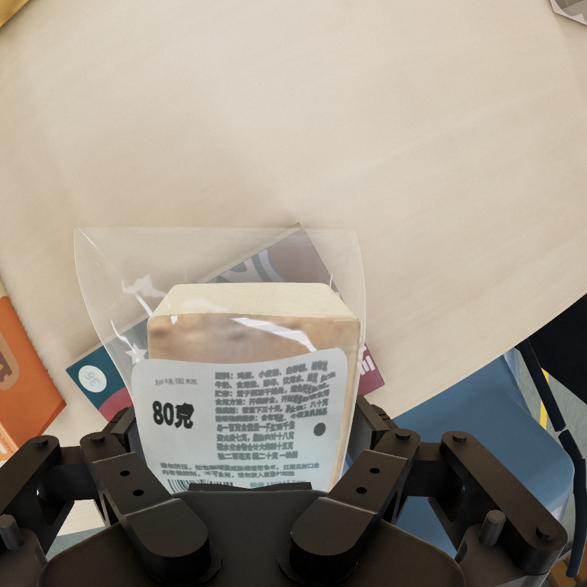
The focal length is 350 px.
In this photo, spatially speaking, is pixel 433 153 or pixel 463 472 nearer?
pixel 463 472

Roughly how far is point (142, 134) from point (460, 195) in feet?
0.542

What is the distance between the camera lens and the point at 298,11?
13.7 centimetres

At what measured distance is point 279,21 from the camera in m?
0.137

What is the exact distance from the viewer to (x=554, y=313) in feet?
0.678

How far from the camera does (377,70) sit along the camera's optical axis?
15.0 centimetres

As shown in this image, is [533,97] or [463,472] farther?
[533,97]

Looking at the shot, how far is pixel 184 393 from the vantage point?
99mm

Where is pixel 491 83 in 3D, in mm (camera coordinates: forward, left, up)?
(157, -116, 121)

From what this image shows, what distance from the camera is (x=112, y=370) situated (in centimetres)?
15.9

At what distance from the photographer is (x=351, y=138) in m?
0.159

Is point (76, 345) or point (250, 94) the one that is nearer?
point (250, 94)

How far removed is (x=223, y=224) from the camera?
0.537 ft

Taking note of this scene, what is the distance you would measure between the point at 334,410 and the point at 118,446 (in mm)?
68

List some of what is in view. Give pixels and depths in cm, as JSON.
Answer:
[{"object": "gold snack packet", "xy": [5, 5], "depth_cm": 9.6}]

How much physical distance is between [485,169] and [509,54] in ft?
0.264

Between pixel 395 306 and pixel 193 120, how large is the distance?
140 millimetres

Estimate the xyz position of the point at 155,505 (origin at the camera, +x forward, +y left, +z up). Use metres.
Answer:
(0.058, 0.027, -0.042)
